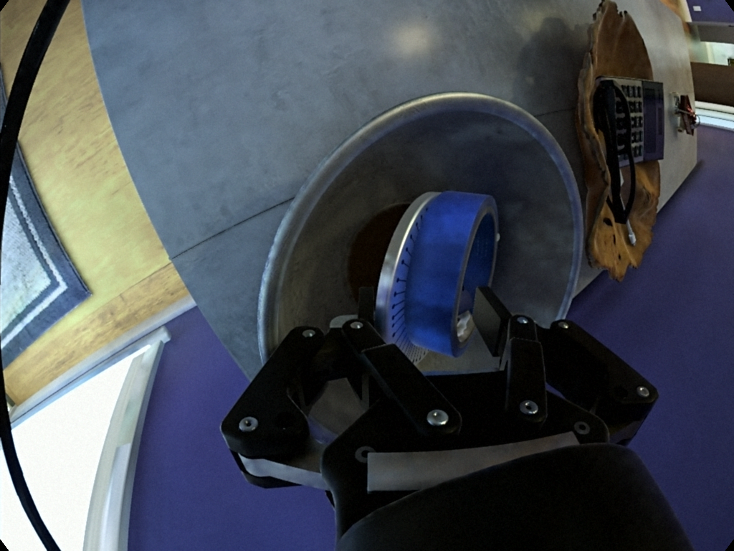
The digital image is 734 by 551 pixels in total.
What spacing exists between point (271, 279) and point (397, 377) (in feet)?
0.17

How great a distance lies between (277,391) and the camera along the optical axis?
0.277ft

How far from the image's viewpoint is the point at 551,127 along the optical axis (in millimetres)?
223

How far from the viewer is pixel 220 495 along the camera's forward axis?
271mm

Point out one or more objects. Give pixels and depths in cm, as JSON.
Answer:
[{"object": "black sunglasses", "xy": [616, 117], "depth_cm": 20.7}]

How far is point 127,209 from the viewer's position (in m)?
0.70

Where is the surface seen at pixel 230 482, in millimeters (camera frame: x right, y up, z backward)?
(-161, -244, -286)

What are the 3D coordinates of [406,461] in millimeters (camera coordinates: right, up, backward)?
(9, -42, -62)

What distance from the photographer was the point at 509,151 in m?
0.15

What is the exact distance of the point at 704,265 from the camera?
0.902 feet

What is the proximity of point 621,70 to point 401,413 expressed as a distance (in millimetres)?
421

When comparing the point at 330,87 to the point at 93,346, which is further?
the point at 93,346

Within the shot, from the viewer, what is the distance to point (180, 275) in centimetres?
15.5

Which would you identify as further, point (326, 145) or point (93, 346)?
point (93, 346)

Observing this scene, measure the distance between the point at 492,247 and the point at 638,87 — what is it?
11.50 inches

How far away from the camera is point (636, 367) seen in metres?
0.23

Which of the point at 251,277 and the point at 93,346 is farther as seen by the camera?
the point at 93,346

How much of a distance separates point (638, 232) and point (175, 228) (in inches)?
19.27
